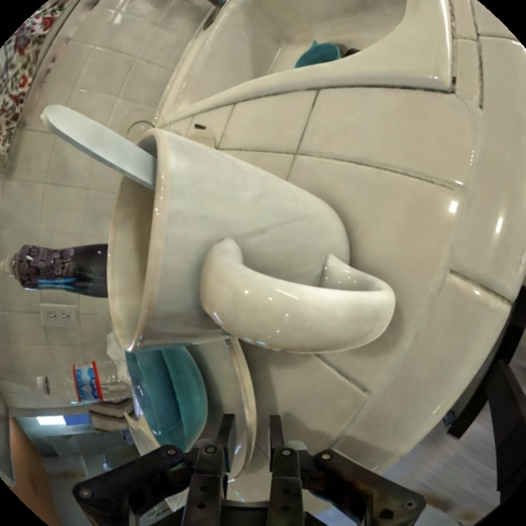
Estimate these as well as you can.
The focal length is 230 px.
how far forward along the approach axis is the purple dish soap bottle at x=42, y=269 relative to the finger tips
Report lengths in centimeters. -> around 5.9 cm
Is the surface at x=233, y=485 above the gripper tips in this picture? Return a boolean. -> false
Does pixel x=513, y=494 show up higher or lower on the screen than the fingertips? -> lower
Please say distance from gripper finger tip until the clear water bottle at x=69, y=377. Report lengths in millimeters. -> around 287 mm
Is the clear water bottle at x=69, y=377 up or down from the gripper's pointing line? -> down
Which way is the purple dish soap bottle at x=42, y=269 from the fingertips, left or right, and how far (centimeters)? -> left by 26.3 cm
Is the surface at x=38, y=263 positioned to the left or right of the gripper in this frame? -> left
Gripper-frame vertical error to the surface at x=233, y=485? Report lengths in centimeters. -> down by 13.6 cm
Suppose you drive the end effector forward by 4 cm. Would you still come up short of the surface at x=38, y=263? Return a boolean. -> true
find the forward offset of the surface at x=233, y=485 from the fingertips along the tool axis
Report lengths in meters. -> around 0.062 m
